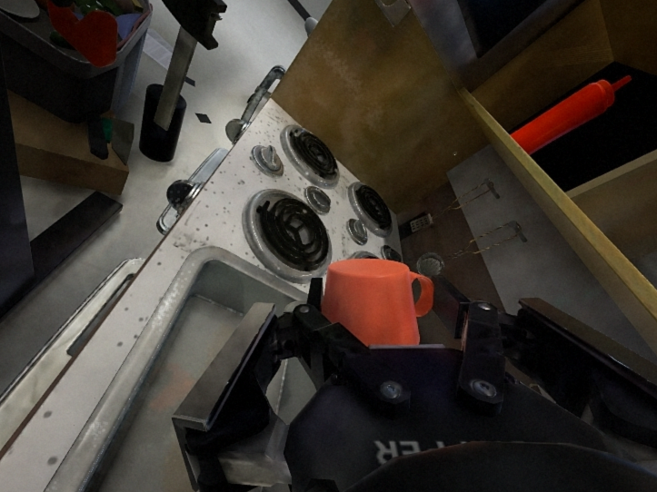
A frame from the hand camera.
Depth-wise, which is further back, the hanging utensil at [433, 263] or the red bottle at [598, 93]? The hanging utensil
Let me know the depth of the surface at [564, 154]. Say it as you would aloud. Three hundred sixty-six millimetres
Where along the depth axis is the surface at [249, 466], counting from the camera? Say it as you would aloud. Sixty-three millimetres
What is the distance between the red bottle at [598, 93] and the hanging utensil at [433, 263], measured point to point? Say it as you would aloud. Two hundred fifty-nine millimetres
